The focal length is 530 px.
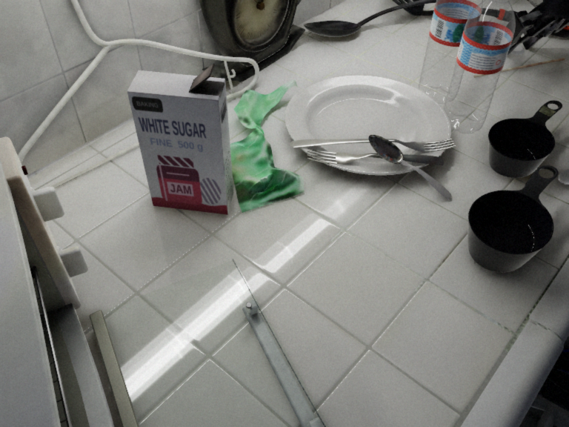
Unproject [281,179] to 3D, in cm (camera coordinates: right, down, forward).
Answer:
(-0.3, -4.3, 67.4)

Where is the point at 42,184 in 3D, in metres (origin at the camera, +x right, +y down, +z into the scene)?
(-0.311, -0.037, 0.687)

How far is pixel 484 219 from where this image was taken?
629mm

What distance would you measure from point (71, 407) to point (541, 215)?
0.52m

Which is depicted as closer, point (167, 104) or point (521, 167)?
point (167, 104)

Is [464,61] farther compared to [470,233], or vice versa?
[464,61]

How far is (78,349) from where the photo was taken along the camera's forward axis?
1.585 ft

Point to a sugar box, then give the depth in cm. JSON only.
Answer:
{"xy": [192, 167], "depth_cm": 60.5}

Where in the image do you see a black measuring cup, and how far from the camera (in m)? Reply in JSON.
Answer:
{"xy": [506, 245], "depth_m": 0.603}

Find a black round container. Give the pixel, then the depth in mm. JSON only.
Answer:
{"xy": [510, 152], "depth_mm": 740}

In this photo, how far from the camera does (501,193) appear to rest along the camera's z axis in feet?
2.03

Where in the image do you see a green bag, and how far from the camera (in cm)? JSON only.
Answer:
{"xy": [250, 157], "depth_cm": 69.3}

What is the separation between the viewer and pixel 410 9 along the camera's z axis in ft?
3.30

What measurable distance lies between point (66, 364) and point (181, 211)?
0.783ft

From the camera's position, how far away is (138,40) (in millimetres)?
687

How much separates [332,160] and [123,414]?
0.39 meters

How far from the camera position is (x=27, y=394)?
284mm

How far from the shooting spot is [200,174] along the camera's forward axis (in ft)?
2.00

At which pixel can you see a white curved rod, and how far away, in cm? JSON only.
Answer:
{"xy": [97, 41], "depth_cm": 65.1}

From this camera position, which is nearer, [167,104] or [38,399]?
[38,399]

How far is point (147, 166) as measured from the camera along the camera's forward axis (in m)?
0.61

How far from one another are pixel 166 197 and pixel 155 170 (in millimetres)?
43
